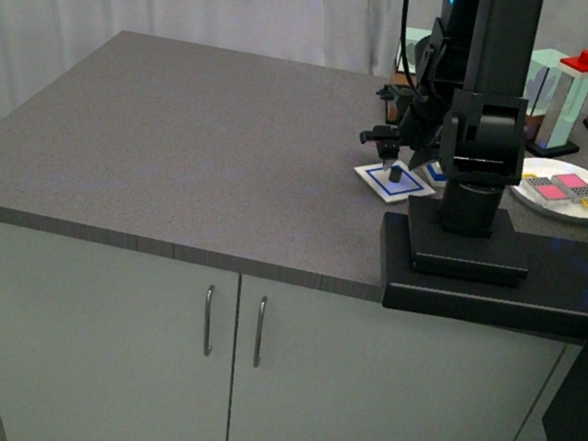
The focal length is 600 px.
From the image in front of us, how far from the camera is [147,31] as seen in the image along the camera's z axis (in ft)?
4.940

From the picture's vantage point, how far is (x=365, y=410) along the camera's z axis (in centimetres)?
98.7

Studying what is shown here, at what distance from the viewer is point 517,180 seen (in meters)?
0.633

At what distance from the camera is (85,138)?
1024mm

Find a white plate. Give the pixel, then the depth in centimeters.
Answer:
(576, 210), 100.8 centimeters

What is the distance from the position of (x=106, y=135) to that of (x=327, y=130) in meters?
0.403

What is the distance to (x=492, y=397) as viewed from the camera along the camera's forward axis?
0.915 metres

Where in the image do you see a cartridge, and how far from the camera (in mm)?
[544,195], 1004 mm

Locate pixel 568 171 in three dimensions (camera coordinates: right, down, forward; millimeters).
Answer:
(502, -90, 1105)

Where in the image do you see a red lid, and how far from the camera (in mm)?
(579,65), 1069 mm

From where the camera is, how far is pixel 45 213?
846 mm

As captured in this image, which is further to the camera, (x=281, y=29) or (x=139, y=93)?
(x=281, y=29)

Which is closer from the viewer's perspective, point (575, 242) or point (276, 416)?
point (575, 242)

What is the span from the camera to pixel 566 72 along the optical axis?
3.554 ft

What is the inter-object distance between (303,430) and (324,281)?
1.202ft

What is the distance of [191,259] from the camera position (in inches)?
32.96

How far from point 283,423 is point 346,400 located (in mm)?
136

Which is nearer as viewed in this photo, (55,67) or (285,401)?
(285,401)

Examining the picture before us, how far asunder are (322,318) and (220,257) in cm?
18.3

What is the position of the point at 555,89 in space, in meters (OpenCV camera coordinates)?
(0.482, -0.241, 1.113)
